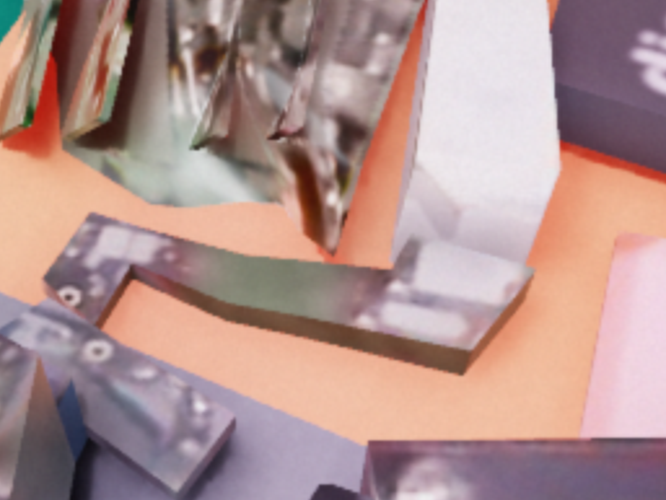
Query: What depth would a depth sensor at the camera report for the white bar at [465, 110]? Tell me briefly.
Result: I'd say 0.209 m.
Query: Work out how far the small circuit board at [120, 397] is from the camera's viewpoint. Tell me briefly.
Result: That's 0.187 m.
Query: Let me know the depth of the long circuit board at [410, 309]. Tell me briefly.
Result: Estimated at 0.207 m.
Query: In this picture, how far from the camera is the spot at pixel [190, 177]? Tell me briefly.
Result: 0.225 m from the camera.
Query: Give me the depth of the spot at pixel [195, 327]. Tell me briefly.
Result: Roughly 0.210 m.
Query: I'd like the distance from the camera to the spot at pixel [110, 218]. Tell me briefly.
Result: The camera is 0.216 m from the spot at pixel [110, 218].
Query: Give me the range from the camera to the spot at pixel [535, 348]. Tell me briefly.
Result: About 0.212 m.
